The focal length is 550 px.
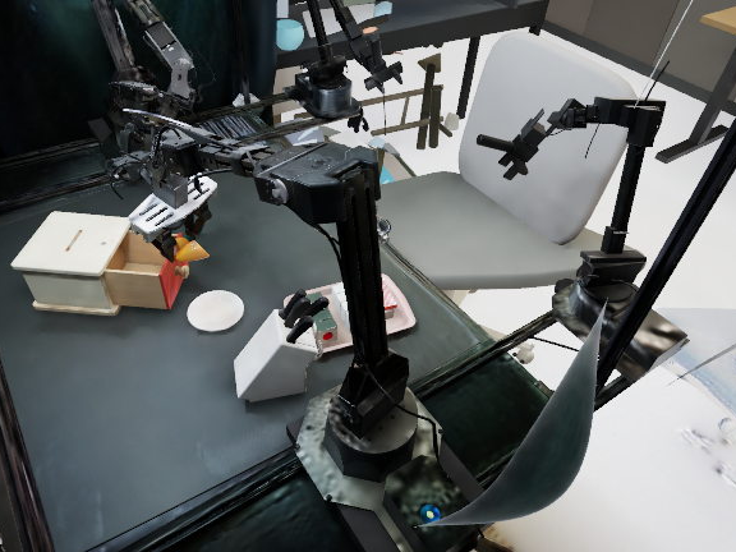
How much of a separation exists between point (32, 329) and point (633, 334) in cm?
96.9

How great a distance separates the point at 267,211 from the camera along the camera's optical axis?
124.7 cm

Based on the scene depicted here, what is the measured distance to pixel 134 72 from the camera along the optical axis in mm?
1221

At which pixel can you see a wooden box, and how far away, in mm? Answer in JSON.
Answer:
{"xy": [79, 276], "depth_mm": 938}

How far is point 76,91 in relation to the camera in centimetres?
135.2

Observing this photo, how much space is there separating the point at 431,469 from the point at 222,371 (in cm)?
39.3

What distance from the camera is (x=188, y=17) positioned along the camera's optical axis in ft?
4.444

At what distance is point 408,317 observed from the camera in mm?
1022

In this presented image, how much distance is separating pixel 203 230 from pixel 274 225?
0.490ft

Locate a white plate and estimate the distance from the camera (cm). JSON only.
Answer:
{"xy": [215, 308], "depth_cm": 102.2}

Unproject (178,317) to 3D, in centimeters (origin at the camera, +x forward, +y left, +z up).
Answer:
(100.6, 34.5, -7.6)

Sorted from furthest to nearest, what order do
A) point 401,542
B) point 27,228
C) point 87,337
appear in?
point 27,228 → point 87,337 → point 401,542

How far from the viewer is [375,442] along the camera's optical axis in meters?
0.722

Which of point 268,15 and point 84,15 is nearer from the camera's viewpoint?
point 84,15

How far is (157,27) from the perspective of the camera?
3.442 ft

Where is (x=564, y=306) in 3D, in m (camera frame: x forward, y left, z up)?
(1.051, -0.371, -0.057)

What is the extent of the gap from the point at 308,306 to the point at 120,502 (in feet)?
1.222

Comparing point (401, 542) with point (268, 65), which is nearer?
point (401, 542)

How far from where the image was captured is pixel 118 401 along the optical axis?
0.872 m

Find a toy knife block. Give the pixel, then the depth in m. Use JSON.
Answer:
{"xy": [265, 360], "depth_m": 0.827}
